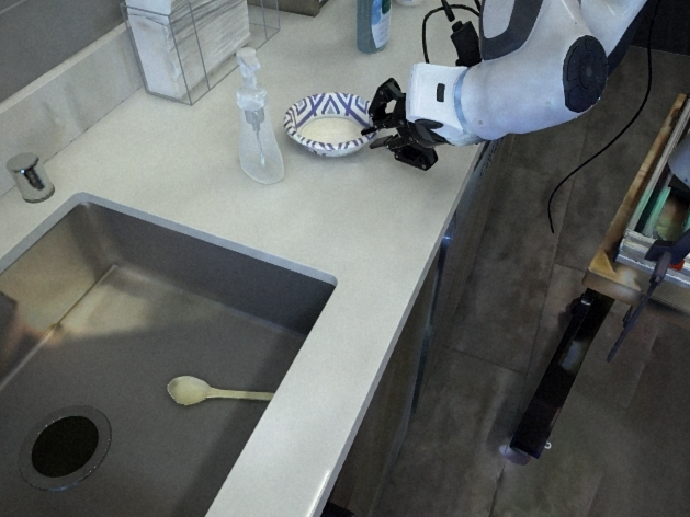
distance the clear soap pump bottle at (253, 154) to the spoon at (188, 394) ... 0.34 meters.
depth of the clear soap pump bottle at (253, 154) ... 0.78 meters.
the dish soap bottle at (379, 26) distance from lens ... 1.02 meters.
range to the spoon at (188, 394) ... 0.76 meters.
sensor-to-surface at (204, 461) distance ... 0.70 meters.
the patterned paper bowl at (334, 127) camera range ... 0.89 meters.
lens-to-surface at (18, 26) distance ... 0.75 meters.
